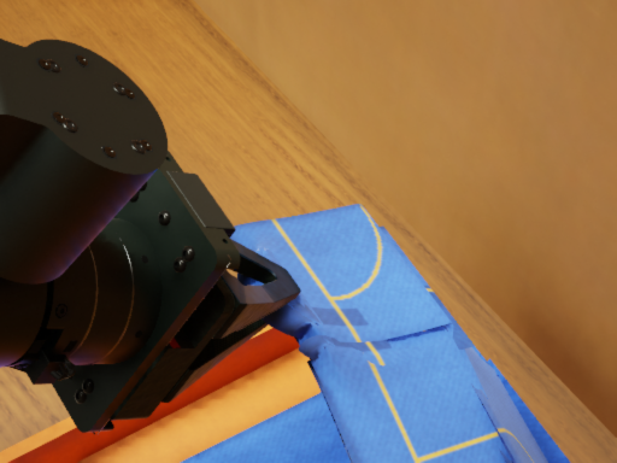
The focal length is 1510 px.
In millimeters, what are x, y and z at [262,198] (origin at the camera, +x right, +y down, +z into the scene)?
(-30, -21, 968)

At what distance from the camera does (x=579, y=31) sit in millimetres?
718

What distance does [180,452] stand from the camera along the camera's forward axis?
33.33 inches

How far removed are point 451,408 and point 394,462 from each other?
0.150ft

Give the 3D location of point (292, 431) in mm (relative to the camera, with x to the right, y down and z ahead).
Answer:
(-9, 112, 847)

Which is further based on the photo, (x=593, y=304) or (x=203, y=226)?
(x=593, y=304)

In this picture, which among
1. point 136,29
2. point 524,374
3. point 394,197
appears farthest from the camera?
point 136,29

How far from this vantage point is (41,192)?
47.0 cm

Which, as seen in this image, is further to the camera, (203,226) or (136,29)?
(136,29)

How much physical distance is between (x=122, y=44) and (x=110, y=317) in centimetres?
52.1

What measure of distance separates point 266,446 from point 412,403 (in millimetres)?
183

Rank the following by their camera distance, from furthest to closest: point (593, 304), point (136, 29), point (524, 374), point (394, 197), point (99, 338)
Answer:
1. point (136, 29)
2. point (394, 197)
3. point (524, 374)
4. point (593, 304)
5. point (99, 338)

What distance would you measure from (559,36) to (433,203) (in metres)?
0.21

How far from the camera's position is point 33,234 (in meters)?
0.48

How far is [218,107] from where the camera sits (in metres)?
1.01

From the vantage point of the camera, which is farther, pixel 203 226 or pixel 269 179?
pixel 269 179

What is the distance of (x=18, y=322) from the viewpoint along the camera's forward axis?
525mm

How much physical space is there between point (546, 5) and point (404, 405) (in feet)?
0.68

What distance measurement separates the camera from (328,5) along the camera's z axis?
91.4 centimetres

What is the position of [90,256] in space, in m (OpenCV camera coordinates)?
(-0.079, 0.009, 0.552)

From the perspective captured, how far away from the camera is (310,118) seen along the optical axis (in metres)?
1.01

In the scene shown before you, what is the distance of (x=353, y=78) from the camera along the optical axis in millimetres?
930

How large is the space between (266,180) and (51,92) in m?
0.51
